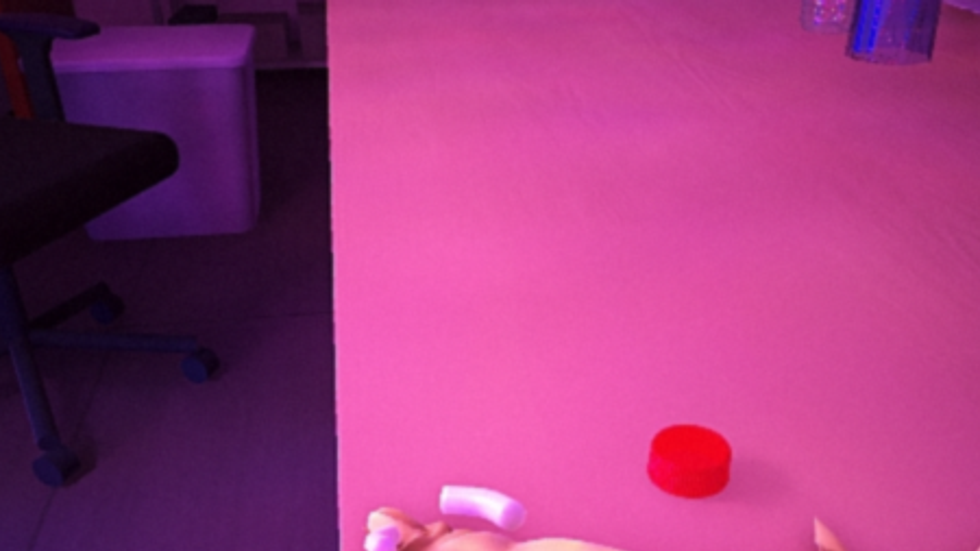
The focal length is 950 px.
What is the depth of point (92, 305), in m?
2.05
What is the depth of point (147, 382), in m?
1.87
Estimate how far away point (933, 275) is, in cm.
52.2
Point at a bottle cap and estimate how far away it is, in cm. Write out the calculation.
Pixel: (674, 456)
Edges: (649, 457), (729, 465)
Size in the image = sqrt((729 - 649)^2 + (465 - 457)^2) = 80 px
Physical size ≈ 3.0 cm
Depth = focal length * physical size / size in the image = 950 * 3.0 / 80 = 35.6 cm
